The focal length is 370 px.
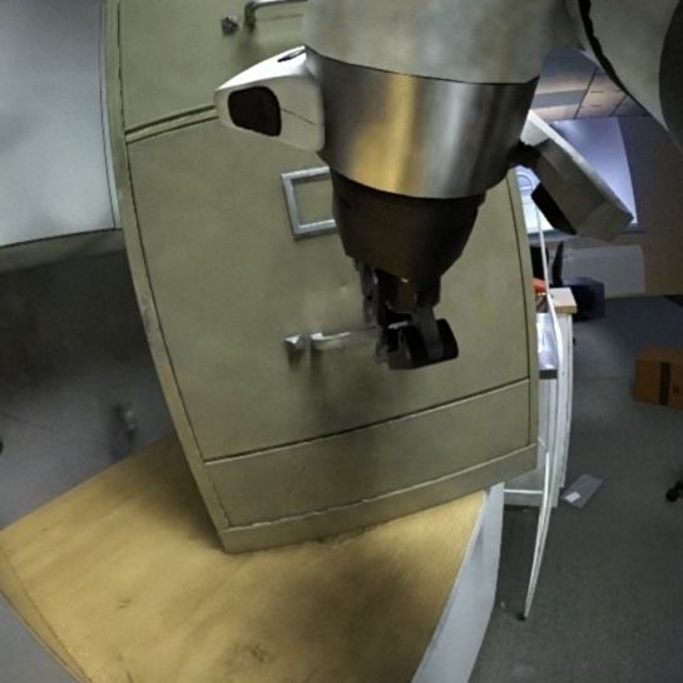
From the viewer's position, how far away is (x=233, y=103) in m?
0.133

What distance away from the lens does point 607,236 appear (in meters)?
0.146

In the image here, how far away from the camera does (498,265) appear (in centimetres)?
34.2

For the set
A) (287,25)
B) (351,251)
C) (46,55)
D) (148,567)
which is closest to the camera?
(351,251)

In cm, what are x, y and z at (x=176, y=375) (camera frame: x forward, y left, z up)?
(31.0, 14.7, -3.0)

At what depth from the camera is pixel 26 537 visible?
37.9 cm

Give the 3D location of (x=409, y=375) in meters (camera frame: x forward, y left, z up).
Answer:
(0.348, -0.064, -0.032)

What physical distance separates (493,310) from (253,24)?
0.365m

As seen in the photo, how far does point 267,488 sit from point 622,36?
1.310ft

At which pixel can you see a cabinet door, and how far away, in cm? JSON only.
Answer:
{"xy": [38, 159], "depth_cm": 50.1}

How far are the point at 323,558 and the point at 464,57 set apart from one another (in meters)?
0.402

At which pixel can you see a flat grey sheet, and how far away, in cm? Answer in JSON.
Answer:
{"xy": [582, 494], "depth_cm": 138.0}

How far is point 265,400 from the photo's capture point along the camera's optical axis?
32.9 centimetres

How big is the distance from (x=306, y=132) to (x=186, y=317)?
223mm

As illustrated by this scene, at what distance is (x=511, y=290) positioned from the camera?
0.350m

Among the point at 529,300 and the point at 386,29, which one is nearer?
the point at 386,29

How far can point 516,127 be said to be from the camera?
104mm

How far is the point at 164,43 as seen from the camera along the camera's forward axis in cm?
24.4

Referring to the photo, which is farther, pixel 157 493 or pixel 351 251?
pixel 157 493
